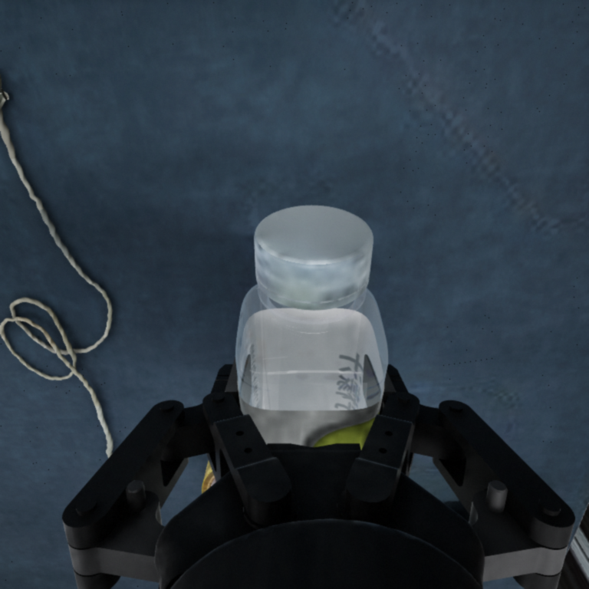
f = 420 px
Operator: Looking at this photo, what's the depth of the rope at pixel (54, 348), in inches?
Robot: 13.5 inches
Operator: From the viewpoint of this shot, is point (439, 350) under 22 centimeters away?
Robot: no
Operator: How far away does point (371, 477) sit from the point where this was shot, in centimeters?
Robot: 11.4 centimeters
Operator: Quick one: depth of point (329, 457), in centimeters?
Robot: 13.4 centimeters
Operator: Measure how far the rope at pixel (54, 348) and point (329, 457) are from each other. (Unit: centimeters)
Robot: 29.2 centimeters
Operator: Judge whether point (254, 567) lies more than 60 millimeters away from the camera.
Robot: yes
